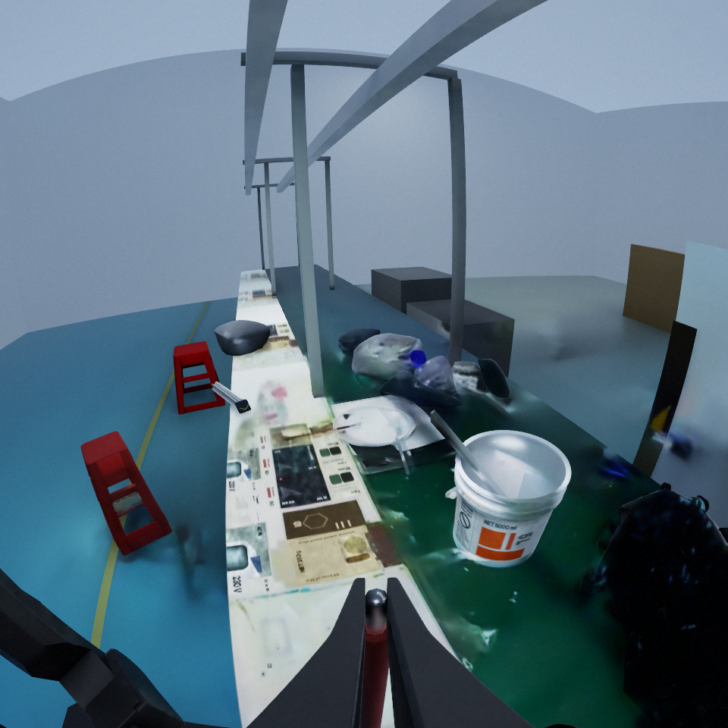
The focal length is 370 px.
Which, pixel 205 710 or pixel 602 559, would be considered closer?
pixel 602 559

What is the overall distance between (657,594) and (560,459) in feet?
1.122

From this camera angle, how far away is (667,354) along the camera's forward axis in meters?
1.361

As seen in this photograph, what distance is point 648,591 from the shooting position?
1.467 ft

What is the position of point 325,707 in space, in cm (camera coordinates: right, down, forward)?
(-0.7, 6.4, 4.8)

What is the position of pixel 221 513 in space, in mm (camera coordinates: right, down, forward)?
(-738, 776, 1720)

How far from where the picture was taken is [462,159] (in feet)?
3.721

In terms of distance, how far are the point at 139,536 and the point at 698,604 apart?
78.60 inches

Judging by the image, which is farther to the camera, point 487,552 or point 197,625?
point 197,625

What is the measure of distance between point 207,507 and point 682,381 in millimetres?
2461

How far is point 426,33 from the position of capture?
0.652 metres

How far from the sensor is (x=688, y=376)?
49.77 inches

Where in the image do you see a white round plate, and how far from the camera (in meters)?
(349, 425), 1.134 meters

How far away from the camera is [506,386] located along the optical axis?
1.295 meters

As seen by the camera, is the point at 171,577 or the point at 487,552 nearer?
the point at 487,552

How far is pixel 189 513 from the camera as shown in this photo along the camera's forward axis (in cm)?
170.4

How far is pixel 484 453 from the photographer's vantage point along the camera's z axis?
725 mm

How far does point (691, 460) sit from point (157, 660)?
2.441 meters
